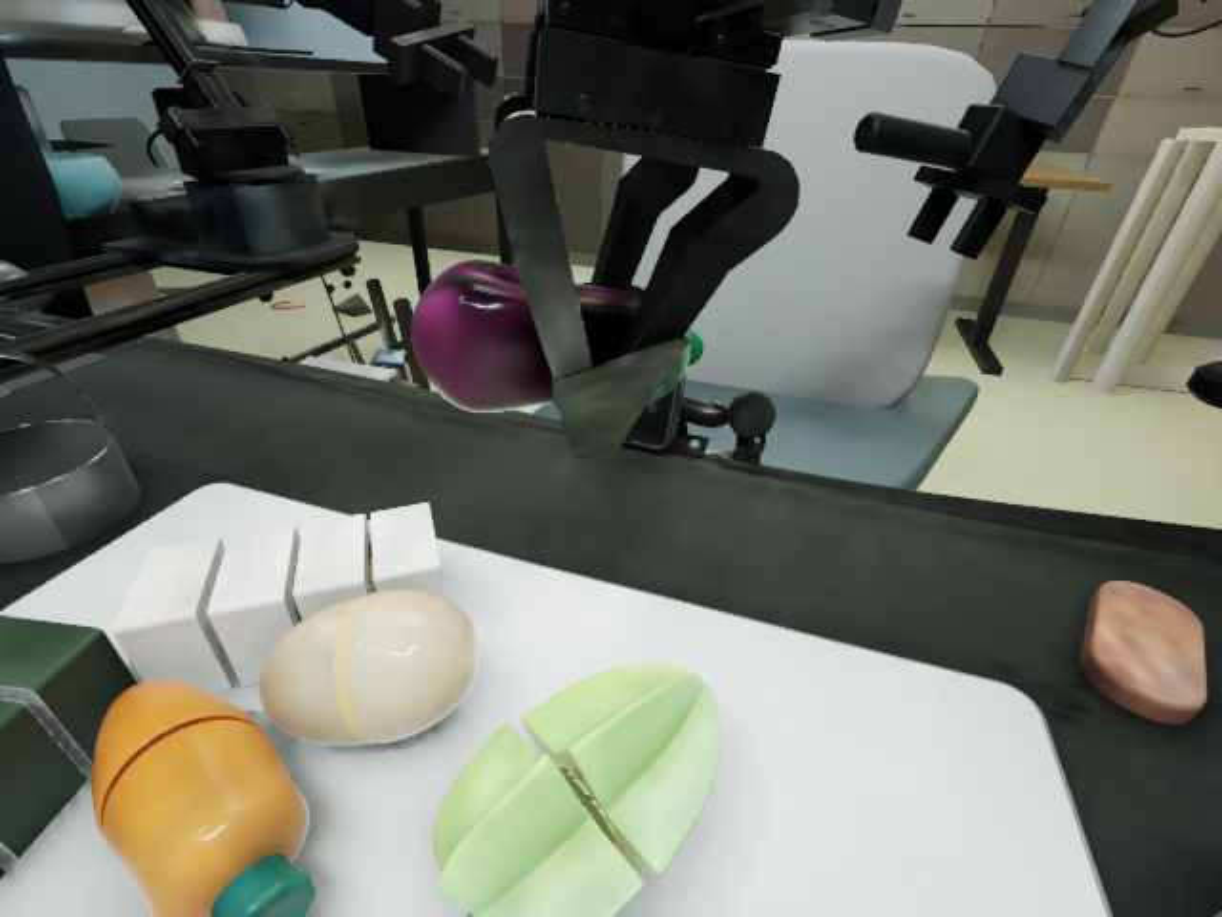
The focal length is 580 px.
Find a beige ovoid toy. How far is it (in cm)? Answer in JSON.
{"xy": [400, 675], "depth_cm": 15.5}
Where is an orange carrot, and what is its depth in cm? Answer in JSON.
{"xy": [216, 822], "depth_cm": 12.5}
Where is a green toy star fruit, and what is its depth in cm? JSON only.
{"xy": [514, 837], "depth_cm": 11.9}
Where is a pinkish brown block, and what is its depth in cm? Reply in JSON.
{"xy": [1131, 619], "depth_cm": 22.4}
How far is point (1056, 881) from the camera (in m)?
0.151
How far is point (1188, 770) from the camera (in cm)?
18.5
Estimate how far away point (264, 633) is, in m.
0.181
